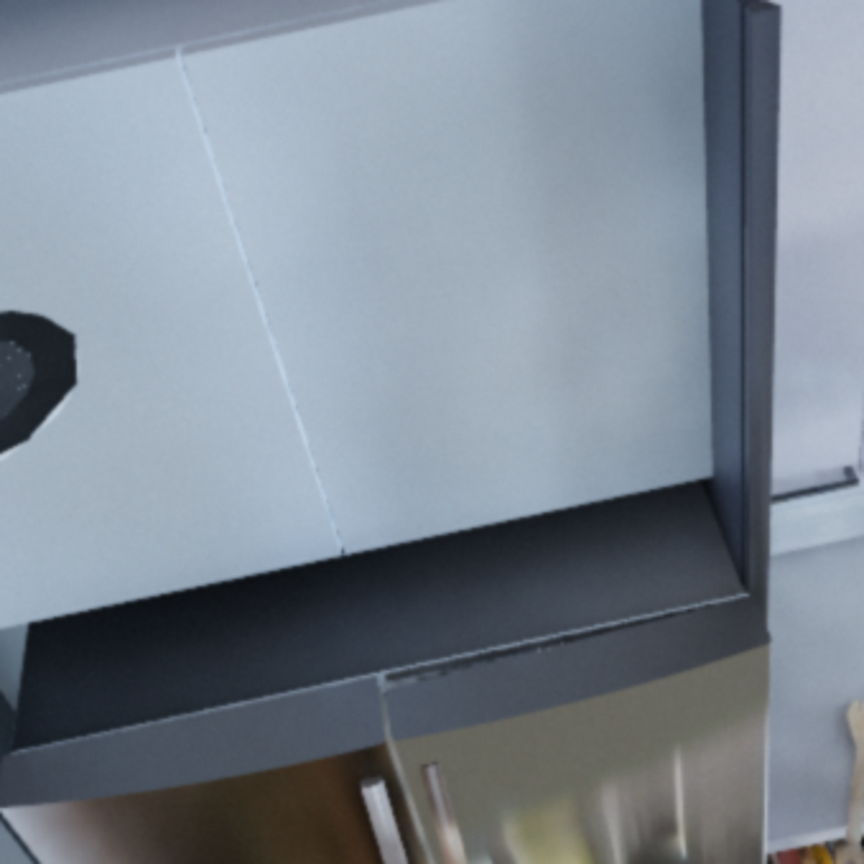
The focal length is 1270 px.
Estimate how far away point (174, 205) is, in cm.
121.9
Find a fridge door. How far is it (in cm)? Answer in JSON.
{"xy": [643, 821], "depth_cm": 164.2}
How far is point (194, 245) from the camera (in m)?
1.253
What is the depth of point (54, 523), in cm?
147.5
